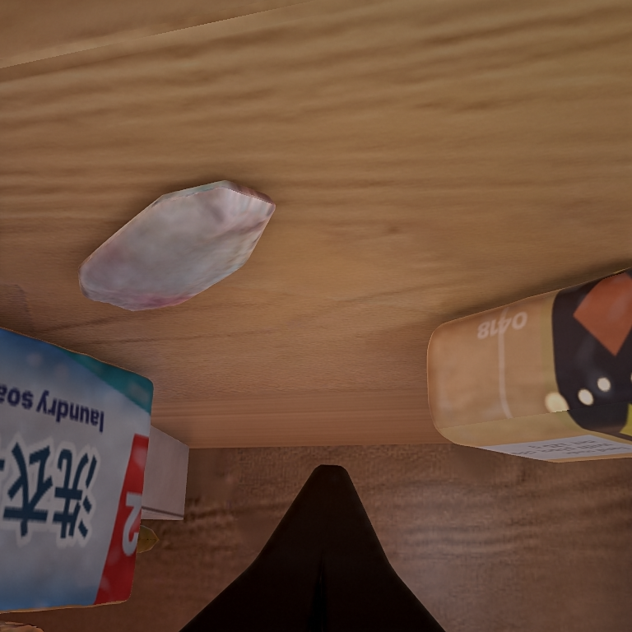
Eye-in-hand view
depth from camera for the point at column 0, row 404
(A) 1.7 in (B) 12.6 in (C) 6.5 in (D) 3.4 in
C
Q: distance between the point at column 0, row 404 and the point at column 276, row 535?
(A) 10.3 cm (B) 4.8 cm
A
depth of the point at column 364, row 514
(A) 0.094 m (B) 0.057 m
A
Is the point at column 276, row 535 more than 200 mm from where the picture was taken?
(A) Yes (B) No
B
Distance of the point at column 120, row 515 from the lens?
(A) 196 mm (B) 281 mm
A
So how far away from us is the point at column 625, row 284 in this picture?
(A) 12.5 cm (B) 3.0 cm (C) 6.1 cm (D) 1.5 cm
A
